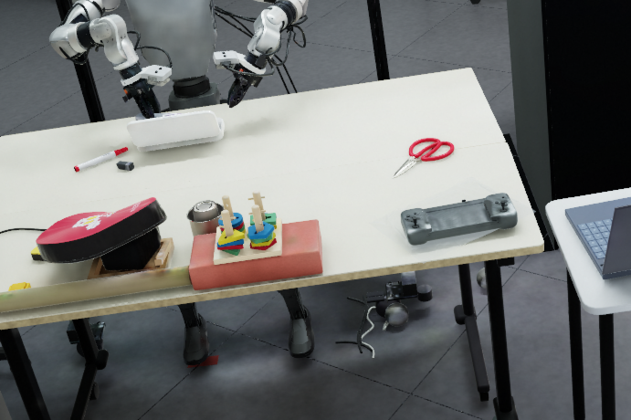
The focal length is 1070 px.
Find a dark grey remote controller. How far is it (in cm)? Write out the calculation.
Position in the image: (493, 209)
Endpoints: (402, 229), (514, 209)
Size in the image = sqrt((514 - 402)^2 + (229 - 209)^2) = 114 px
True size ≈ 21.2 cm
Depth = focal length * true size / size in the image = 1070 * 21.2 / 114 = 199.0 cm
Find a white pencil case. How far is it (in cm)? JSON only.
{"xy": [142, 130], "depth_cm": 243.2}
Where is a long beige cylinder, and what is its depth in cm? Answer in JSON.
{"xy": [120, 282], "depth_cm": 197.4}
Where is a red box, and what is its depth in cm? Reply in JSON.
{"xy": [294, 258], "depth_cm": 194.6}
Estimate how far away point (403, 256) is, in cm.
198.1
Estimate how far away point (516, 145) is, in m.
3.851
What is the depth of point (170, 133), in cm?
245.3
